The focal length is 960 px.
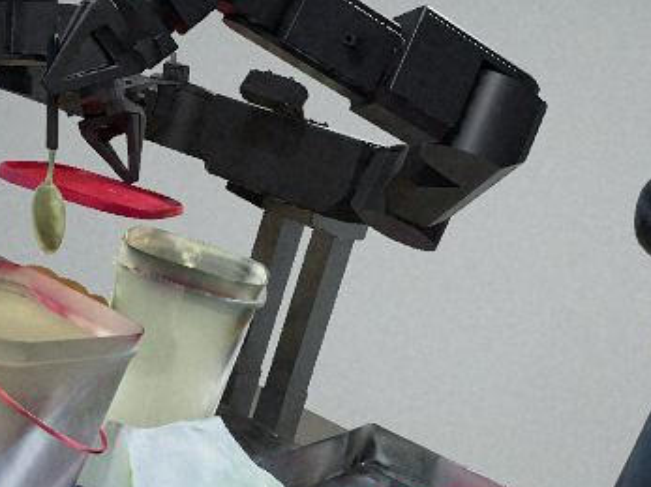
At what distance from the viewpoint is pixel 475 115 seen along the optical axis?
36.36 inches

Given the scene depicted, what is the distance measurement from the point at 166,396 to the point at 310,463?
0.185 m

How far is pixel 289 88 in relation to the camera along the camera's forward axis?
129.3 cm

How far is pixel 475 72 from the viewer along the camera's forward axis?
919mm

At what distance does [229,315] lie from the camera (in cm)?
102.4

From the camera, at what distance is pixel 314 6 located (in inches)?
34.03

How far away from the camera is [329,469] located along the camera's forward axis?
113.9 cm

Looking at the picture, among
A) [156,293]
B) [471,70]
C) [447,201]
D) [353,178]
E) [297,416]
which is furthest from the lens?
[297,416]

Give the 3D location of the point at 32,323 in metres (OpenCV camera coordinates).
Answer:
(-0.235, 0.064, 0.769)

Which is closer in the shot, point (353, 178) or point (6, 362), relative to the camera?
point (6, 362)

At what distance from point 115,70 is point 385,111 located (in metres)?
0.252

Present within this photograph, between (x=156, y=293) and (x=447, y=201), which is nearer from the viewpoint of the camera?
(x=156, y=293)

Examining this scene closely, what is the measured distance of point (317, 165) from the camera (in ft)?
4.390

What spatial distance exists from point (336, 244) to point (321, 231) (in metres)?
0.031

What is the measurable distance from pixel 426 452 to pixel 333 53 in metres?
0.541

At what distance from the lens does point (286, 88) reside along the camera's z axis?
1295 millimetres

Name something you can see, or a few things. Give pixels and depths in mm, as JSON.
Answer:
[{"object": "loose red lid", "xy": [128, 197], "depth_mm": 1055}, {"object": "black handled spoon", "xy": [49, 210], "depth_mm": 815}]

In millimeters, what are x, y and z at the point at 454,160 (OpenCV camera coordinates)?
(127, -82, 953)
